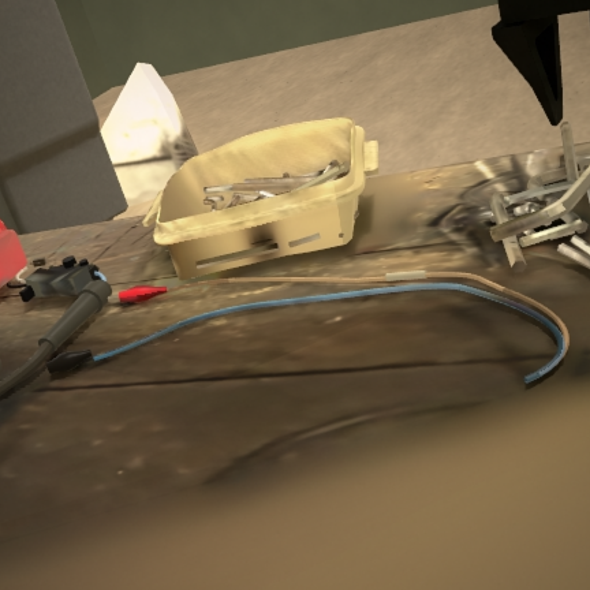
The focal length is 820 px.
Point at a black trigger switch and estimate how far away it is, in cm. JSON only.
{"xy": [60, 280], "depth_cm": 64.2}
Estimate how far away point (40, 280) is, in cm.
65.8
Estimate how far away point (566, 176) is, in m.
0.59
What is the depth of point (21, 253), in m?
0.71
